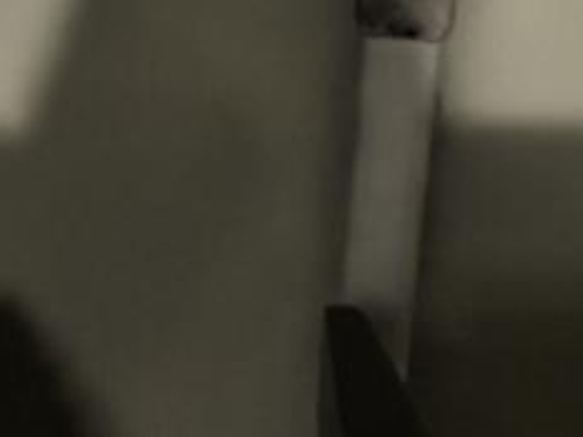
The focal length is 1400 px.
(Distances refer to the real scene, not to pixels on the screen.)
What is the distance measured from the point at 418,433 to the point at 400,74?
0.04 metres

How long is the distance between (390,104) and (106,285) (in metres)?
0.03

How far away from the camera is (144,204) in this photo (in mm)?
134

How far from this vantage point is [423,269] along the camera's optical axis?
0.447ft

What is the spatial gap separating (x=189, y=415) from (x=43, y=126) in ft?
0.11

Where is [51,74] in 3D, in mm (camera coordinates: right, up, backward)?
(-23, 14, -130)

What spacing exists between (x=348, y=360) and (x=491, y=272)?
0.106 ft

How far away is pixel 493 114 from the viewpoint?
0.13 metres

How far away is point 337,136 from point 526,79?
0.060 feet

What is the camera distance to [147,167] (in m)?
0.13

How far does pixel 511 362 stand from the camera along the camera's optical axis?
0.459 ft

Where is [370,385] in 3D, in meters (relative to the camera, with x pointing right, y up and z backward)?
(0.006, -0.012, -0.105)

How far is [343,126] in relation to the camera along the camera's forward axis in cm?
13.2

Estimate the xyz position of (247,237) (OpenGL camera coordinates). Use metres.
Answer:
(-0.004, -0.002, -0.135)

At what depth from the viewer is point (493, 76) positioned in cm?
13.1

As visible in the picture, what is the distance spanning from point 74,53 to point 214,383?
36 millimetres

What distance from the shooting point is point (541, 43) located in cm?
13.1

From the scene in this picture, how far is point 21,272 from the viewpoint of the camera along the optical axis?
135 mm
